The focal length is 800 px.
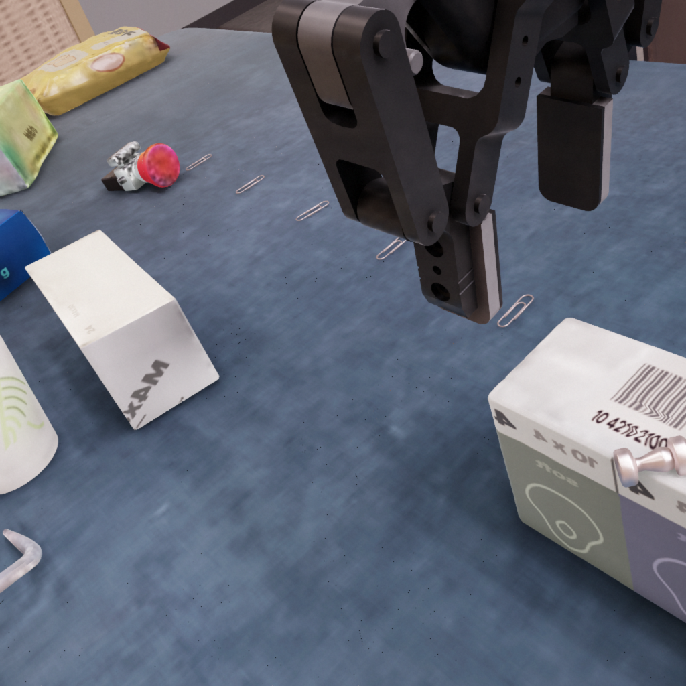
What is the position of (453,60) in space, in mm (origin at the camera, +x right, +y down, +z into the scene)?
(26, -67, 192)

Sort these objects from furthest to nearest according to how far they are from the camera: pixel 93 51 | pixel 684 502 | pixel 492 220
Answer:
pixel 93 51 → pixel 684 502 → pixel 492 220

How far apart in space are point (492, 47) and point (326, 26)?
0.150 ft

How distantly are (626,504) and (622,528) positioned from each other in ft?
0.051

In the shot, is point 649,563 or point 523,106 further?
point 649,563

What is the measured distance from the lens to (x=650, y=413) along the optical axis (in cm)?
25.5

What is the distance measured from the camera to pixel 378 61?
6.08 inches

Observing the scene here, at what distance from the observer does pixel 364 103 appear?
0.160 meters

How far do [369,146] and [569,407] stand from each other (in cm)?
13.6

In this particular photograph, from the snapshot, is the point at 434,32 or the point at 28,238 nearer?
the point at 434,32

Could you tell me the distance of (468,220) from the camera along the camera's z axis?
0.200m

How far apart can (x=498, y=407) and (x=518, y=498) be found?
2.06 inches

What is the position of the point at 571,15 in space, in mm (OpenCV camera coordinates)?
(58, -84, 205)

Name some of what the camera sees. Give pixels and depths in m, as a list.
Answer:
- beaded rod (675,460): 0.232 m
- white box (98,274): 0.471 m

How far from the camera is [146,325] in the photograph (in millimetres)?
424

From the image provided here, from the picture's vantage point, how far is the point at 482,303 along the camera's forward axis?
228mm

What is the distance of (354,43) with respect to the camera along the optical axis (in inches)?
5.90

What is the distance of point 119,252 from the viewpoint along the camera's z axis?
488 millimetres
